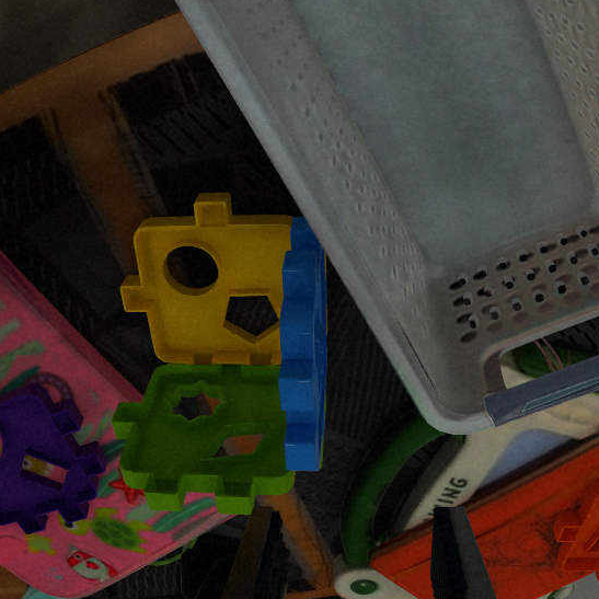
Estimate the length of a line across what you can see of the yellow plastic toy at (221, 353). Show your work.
Physical size ≈ 16.3 cm
Edges: (214, 499), (230, 195)
Size in the image = √((230 - 214)² + (499 - 195)²) = 304 px
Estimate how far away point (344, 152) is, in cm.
28.2
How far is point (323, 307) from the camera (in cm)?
37.1
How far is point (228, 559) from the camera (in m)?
0.499
